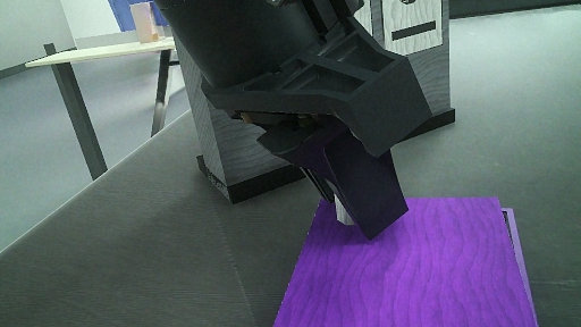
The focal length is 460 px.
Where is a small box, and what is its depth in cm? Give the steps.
Position in the image: (150, 21)
Edge pixels: (142, 3), (153, 41)
Span in pixels = √((153 − 142)² + (41 − 3)²) = 40 px
True span ≈ 10.9 cm
Depth = focal length × true span / span in pixels = 460 × 10.9 / 40 = 125.3 cm
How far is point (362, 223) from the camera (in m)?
0.200
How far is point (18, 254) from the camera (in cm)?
31.5
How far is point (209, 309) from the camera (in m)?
0.233
